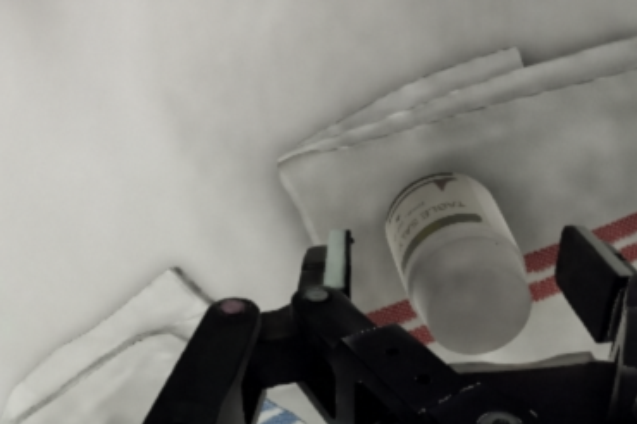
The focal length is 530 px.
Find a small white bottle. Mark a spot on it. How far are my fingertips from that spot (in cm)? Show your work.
Where the fingertips would meet: pixel (453, 248), depth ~ 16.7 cm
Small white bottle: pixel (443, 219), depth ~ 15.6 cm
Ahead = object depth - fingertip depth = 15.6 - 16.7 = -1.1 cm
Right of the fingertips ~ -0.6 cm
Down from the fingertips ~ -1.1 cm
Total distance = sqrt(ahead**2 + right**2 + down**2) = sqrt((-1.1)**2 + (-0.6)**2 + (-1.1)**2) = 1.7 cm
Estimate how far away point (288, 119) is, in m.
0.198
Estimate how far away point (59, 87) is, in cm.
19.6
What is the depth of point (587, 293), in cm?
13.4
